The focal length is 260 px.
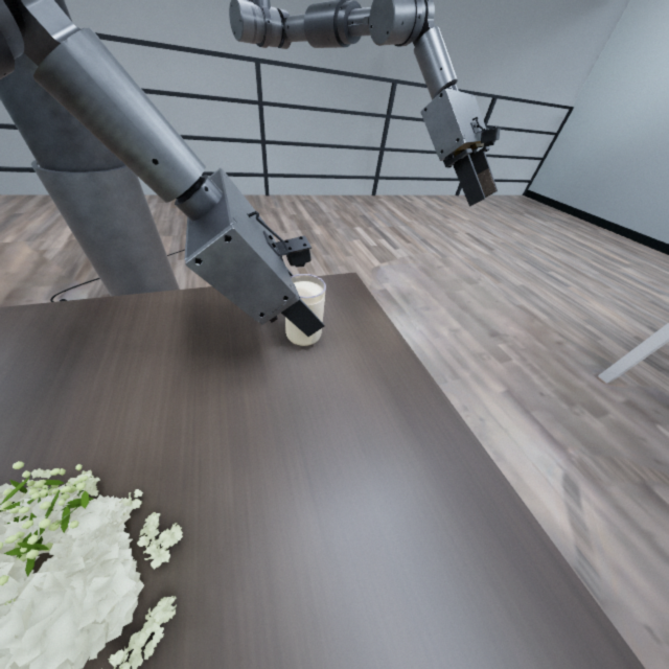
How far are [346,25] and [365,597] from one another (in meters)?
0.804

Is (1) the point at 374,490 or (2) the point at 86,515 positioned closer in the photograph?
(2) the point at 86,515

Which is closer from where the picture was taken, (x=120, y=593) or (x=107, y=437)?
(x=120, y=593)

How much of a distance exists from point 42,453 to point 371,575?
31.4 cm

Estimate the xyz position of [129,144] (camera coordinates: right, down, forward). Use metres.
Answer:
(-0.133, -0.123, 0.168)

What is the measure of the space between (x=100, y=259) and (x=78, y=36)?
22.71 inches

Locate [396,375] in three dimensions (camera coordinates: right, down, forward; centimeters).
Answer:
(8.4, 5.6, 35.1)

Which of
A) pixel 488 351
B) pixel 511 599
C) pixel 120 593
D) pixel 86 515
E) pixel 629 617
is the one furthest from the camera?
pixel 488 351

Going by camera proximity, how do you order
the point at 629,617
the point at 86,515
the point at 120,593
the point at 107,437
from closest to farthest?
the point at 120,593, the point at 86,515, the point at 107,437, the point at 629,617

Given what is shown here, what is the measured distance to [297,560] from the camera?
0.207 m

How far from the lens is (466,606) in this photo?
0.648ft

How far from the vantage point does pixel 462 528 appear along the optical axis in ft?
0.766

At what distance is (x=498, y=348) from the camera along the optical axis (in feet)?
4.988

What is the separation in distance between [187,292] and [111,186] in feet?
0.959

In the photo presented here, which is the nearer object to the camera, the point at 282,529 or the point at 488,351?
the point at 282,529

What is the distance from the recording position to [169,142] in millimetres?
179

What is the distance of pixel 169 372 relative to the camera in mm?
319

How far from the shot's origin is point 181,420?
0.911 ft

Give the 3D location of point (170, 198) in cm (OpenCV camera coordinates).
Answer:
(-12.4, -10.3, 19.7)

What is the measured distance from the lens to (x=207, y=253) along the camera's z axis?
0.591 ft

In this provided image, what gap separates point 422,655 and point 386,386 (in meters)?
0.221

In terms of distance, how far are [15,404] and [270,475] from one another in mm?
281

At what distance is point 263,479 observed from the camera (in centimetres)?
24.6
